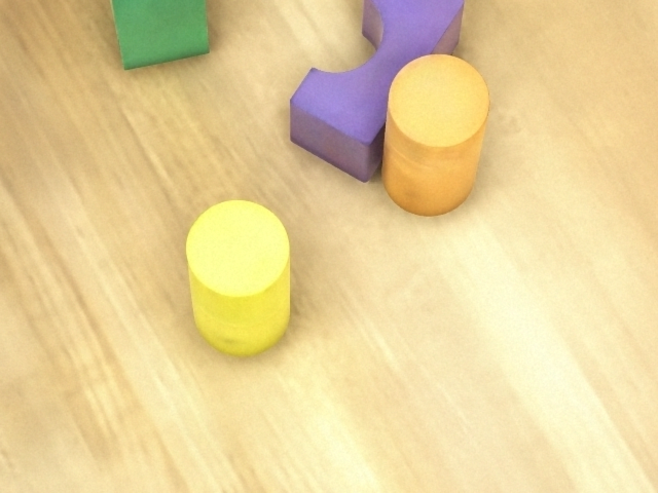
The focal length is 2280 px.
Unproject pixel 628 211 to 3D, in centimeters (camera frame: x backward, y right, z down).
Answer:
(-92.5, 12.2, -1.4)

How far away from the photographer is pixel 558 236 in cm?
92.1

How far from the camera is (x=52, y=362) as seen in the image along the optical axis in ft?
2.959

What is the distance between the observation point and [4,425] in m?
0.893

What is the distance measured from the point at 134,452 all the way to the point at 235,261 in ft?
0.330

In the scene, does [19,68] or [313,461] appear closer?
[313,461]

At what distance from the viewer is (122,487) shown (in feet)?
2.901

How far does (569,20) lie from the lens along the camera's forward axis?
37.60 inches

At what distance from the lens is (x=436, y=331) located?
907 mm

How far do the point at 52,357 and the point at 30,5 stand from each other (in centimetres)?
15.6

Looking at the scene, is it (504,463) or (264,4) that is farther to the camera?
(264,4)

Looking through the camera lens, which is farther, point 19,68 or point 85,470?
point 19,68

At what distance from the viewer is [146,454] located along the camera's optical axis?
35.00 inches

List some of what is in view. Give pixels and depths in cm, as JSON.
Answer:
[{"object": "yellow cylinder", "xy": [238, 289], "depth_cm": 83.3}]

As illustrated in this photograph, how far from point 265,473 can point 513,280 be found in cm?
12.7

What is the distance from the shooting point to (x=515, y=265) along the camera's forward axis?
0.917m

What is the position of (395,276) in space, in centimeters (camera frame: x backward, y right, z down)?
(-91.5, 2.7, 1.2)

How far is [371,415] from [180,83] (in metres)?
0.163
